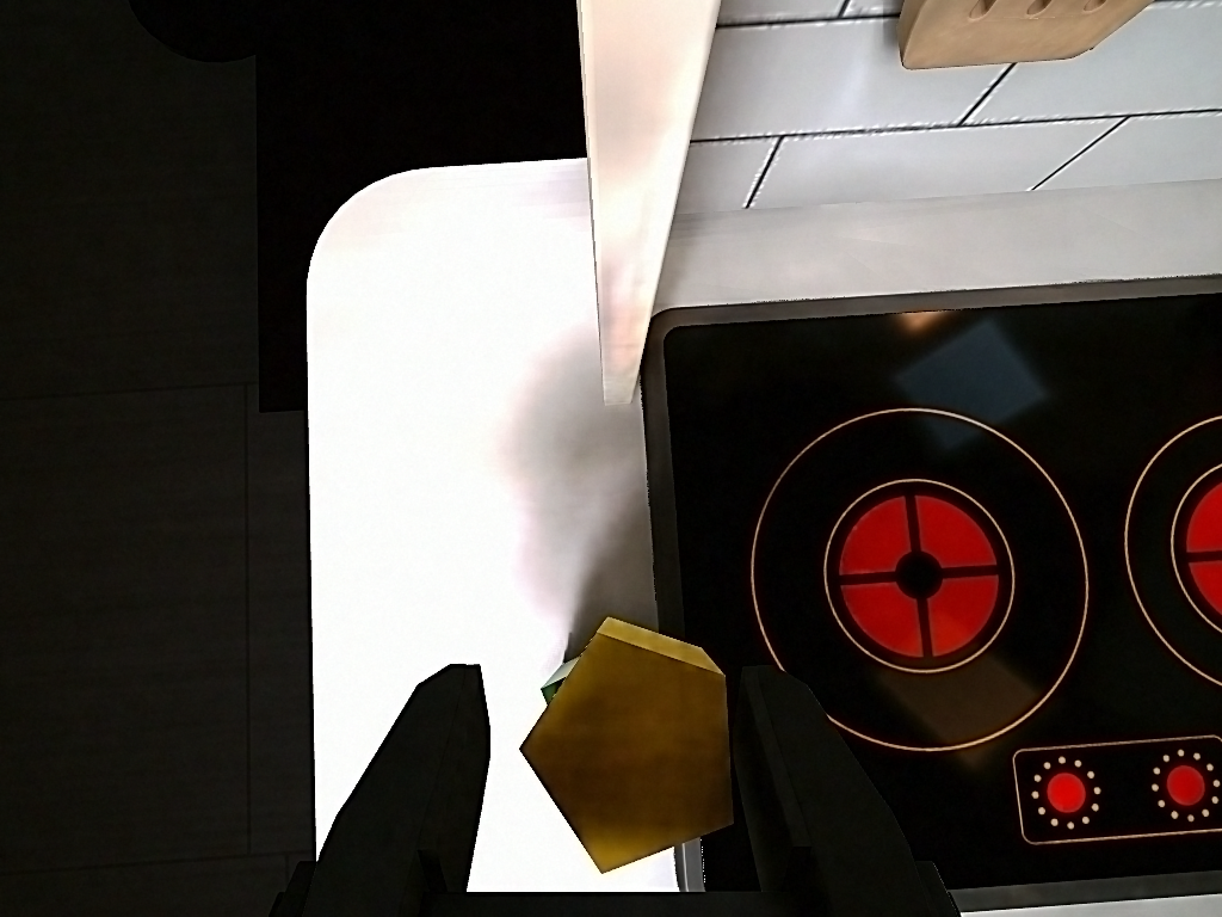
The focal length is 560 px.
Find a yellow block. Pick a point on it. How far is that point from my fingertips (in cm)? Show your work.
Where the fingertips would meet: at (612, 701), depth ≈ 11.6 cm
Yellow block: at (656, 740), depth ≈ 10.1 cm
Ahead = object depth - fingertip depth = 10.1 - 11.6 = -1.5 cm
Right of the fingertips ≈ 0.8 cm
Down from the fingertips ≈ 0.1 cm
Straight-line distance = √(ahead² + right² + down²) = √((-1.5)² + 0.8² + 0.1²) = 1.7 cm
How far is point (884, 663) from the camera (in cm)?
17.5
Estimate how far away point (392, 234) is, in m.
0.19
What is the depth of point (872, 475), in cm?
18.1
